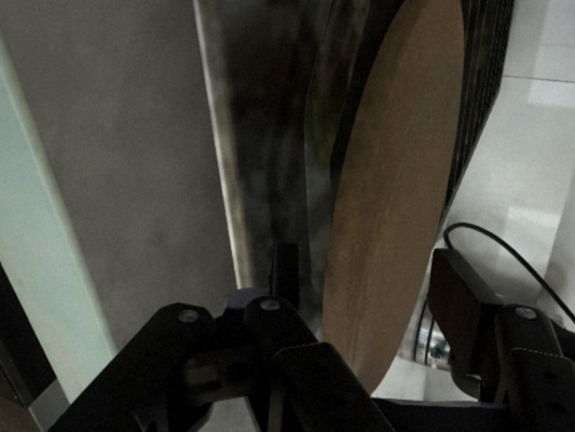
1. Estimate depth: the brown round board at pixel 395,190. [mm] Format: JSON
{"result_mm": 205}
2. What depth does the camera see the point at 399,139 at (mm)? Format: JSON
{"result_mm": 194}
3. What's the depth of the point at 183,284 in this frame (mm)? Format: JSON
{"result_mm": 185}
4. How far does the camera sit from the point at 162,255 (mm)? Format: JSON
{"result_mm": 170}
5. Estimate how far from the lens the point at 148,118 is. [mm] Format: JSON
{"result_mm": 150}
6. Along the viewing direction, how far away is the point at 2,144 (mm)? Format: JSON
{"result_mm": 122}
